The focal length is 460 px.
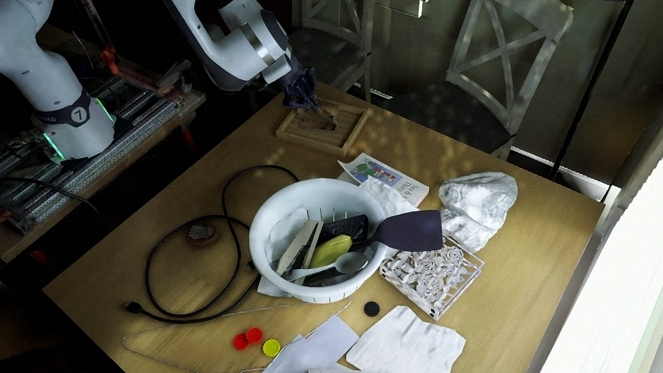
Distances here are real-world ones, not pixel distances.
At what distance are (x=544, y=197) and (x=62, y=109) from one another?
1106 mm

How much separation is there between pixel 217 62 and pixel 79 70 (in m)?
0.631

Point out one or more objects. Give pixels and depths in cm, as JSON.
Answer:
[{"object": "chair", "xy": [478, 126], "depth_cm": 159.5}, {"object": "grey flat sheet", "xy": [334, 334], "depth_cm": 90.5}, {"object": "thin napkin", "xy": [404, 342], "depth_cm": 88.3}, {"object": "brown crumpled packet", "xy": [314, 122], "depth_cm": 129.0}]

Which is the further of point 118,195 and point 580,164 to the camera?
point 580,164

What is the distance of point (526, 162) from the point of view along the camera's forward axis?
202.1cm

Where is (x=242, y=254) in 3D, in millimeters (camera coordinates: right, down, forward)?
(-198, 153, 1038)

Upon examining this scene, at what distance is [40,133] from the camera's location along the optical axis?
1076mm

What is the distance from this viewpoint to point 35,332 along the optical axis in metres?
1.750

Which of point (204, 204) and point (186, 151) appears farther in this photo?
point (186, 151)

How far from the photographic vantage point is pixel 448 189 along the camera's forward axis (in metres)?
1.047

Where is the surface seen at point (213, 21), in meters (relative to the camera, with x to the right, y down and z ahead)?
(-0.454, -0.633, 1.785)

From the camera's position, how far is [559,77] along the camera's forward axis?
1.689 meters

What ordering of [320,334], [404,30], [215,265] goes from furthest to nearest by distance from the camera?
[404,30] → [215,265] → [320,334]

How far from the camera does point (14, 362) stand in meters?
1.682

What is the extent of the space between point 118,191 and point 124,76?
0.343 metres

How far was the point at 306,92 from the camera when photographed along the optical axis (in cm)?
119.7

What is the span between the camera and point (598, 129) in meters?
1.730

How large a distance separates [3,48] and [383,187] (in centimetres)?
76.3
